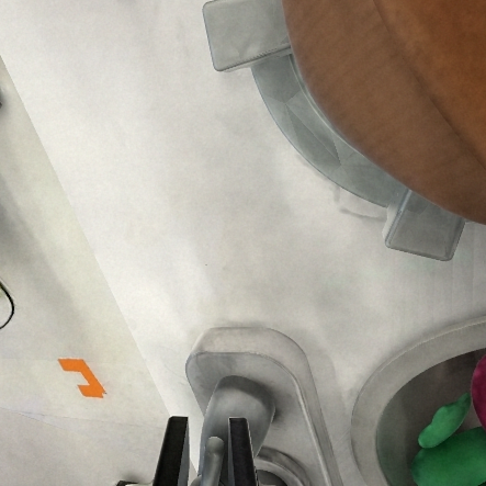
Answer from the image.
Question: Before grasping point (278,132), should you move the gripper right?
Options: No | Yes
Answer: Yes

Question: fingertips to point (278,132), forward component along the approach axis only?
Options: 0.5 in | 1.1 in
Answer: 0.5 in

